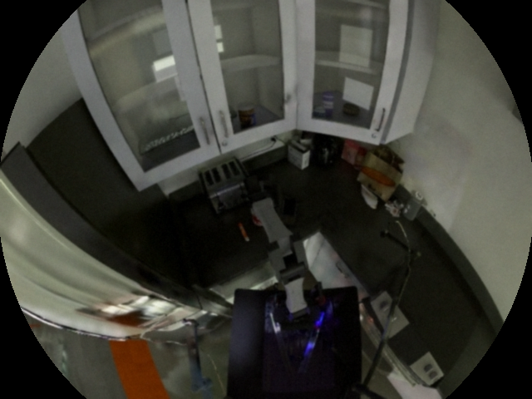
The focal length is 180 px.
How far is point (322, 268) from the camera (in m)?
1.268
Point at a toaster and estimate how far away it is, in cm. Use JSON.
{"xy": [217, 184], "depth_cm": 99.0}
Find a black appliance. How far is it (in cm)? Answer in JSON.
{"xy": [322, 144], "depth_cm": 115.9}
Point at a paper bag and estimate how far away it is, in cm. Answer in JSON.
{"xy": [380, 162], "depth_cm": 88.4}
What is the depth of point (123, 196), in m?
0.490
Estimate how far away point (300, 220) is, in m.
1.025
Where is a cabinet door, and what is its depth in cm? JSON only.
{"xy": [368, 84], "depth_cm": 53.0}
